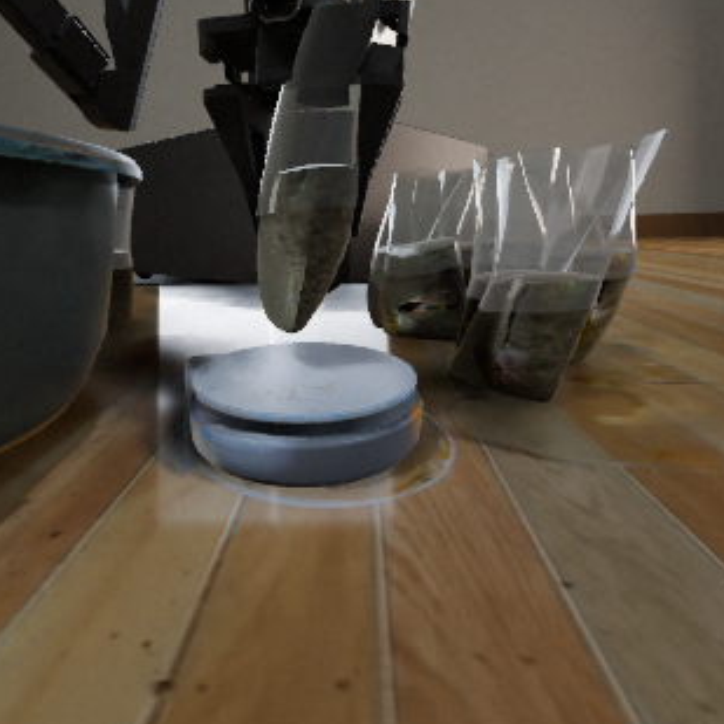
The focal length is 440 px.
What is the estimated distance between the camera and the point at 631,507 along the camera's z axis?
230 mm

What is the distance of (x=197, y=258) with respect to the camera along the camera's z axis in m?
0.681

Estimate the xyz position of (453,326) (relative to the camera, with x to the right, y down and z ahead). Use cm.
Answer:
(8.0, -3.1, 49.9)

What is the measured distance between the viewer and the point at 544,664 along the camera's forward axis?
0.471 feet

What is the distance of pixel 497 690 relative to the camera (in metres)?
0.133

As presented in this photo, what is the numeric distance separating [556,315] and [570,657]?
0.713 feet

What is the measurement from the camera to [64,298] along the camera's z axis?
229 millimetres

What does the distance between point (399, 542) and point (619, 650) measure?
0.077m

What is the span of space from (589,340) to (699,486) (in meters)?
0.197

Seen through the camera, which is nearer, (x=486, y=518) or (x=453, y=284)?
(x=486, y=518)

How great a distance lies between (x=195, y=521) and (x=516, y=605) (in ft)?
0.438

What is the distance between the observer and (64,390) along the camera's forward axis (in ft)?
0.853

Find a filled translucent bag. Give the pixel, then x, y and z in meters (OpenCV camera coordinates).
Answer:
(319, 106), at (-0.027, -0.118, 0.217)

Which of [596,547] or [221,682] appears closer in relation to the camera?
[221,682]

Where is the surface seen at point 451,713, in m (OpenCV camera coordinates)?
(0.021, 0.099, 0.124)

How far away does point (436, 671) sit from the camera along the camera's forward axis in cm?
13.6

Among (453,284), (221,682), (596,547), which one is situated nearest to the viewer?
(221,682)

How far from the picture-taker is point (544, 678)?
0.139 m
